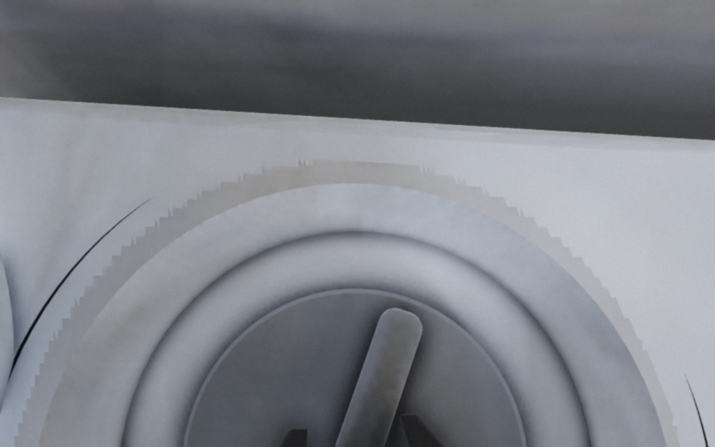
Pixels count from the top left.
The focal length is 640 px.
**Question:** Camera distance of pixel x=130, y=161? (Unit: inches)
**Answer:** 4.4 inches, roughly.

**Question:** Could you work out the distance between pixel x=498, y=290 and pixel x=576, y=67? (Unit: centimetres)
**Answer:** That's roughly 5.3 centimetres.

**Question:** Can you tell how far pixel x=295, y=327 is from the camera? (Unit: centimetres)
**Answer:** Roughly 12.7 centimetres from the viewpoint.

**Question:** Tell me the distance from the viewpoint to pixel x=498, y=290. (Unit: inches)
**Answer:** I'd say 5.5 inches.

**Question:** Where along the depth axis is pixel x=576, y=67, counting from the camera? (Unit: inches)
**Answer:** I'd estimate 5.7 inches.

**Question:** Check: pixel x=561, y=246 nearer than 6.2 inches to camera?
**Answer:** yes

